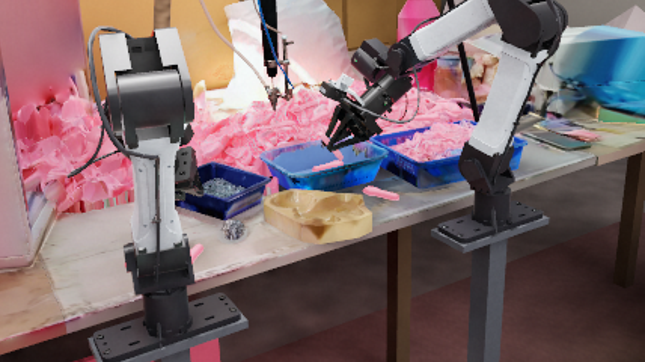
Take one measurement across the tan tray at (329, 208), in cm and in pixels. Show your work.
Physical span ≈ 20.7 cm
Edges: (263, 213), (372, 221)
Span in pixels = √((372 − 263)² + (221 − 213)²) = 109 px
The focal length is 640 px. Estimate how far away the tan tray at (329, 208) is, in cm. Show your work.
Distance from the camera = focal length × physical span ÷ span in pixels = 640 × 20.7 ÷ 109 = 121.5 cm
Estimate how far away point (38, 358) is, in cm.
202.0
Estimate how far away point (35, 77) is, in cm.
177.0
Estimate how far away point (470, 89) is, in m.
1.527
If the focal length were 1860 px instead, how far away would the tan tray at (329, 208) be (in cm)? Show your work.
Distance from the camera = focal length × physical span ÷ span in pixels = 1860 × 20.7 ÷ 109 = 353.2 cm
